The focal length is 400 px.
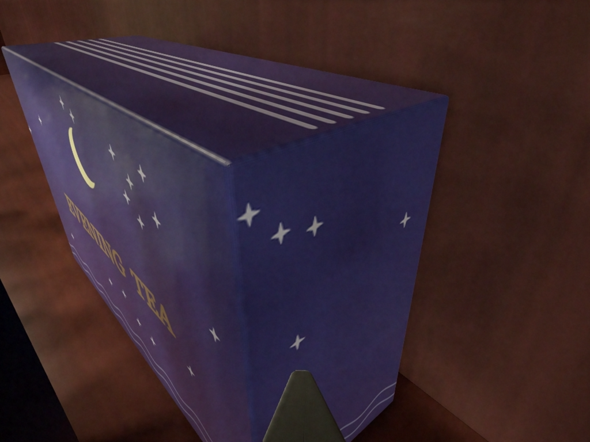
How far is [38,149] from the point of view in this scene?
0.390m

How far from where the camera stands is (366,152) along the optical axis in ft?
0.538

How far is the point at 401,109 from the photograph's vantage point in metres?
0.171

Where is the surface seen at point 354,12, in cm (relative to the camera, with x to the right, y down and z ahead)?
(3.6, -12.9, 24.9)

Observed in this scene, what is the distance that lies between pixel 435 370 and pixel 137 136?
0.260 metres

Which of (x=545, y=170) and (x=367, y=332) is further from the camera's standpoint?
(x=367, y=332)

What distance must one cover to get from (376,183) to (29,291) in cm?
40.7

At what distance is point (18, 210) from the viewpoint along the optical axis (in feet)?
1.880

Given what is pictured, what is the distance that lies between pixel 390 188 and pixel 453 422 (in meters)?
0.206

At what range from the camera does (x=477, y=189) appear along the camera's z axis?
0.225 metres

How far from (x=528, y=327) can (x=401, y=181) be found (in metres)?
0.121

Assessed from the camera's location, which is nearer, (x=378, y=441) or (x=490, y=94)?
(x=490, y=94)

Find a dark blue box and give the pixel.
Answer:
(216,271)

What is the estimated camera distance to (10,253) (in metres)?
0.481

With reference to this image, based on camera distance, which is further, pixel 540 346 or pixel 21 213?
pixel 21 213

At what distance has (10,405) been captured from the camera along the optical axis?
0.628ft

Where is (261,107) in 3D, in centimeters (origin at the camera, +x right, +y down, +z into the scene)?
(-1.4, -4.9, 17.4)

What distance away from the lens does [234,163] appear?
0.402ft
